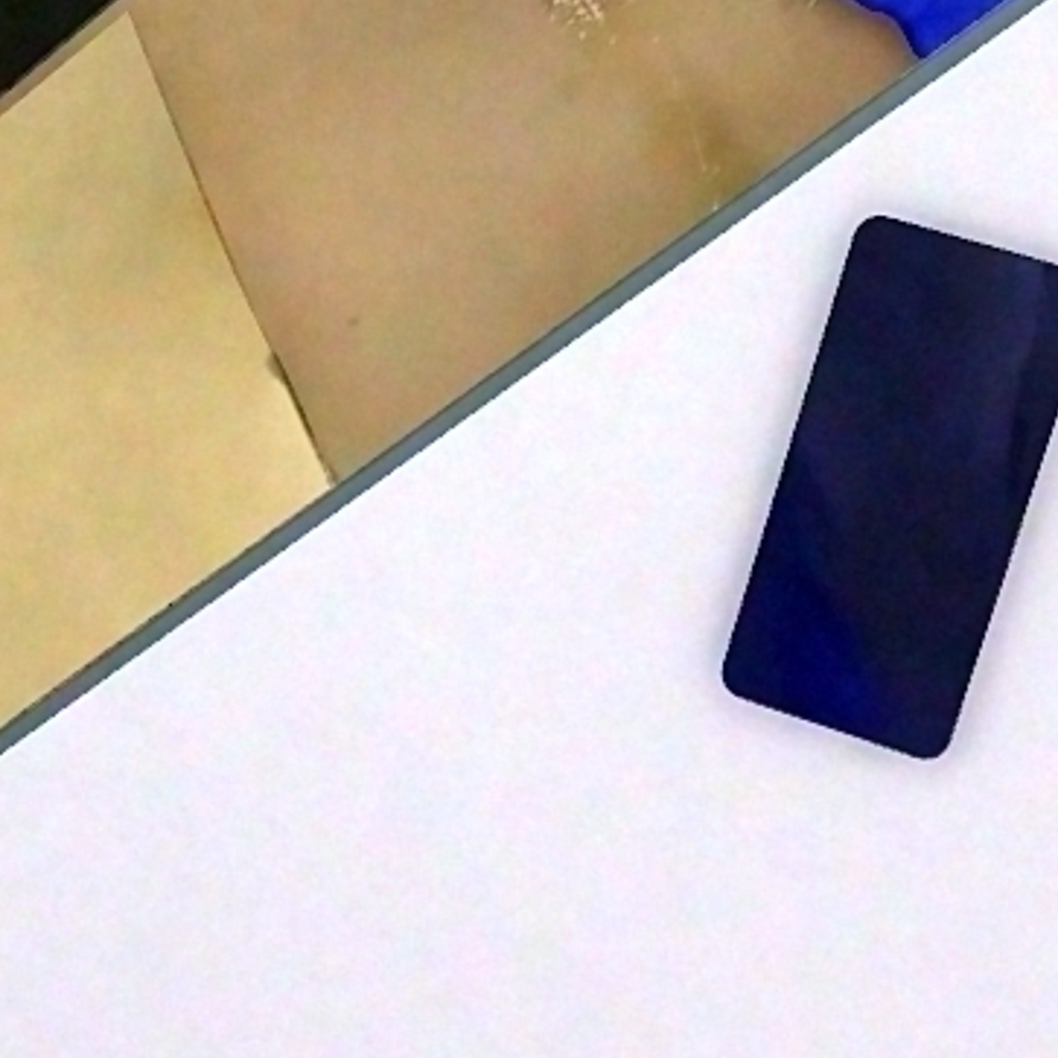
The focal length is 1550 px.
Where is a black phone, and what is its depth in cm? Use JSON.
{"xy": [907, 339], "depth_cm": 45.9}
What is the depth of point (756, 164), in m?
0.90
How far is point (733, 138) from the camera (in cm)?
90.2
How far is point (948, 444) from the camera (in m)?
0.46
